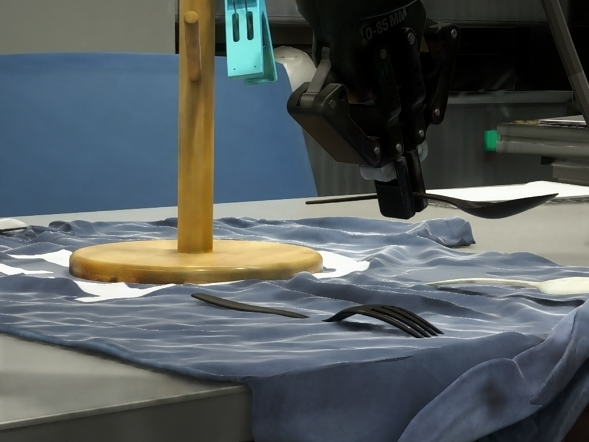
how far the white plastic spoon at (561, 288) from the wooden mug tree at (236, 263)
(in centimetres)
20.8
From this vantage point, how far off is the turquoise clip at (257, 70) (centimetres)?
110.7
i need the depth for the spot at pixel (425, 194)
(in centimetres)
101.0
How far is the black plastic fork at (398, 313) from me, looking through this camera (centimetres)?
90.4
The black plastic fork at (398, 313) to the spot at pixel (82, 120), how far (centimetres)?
114.8
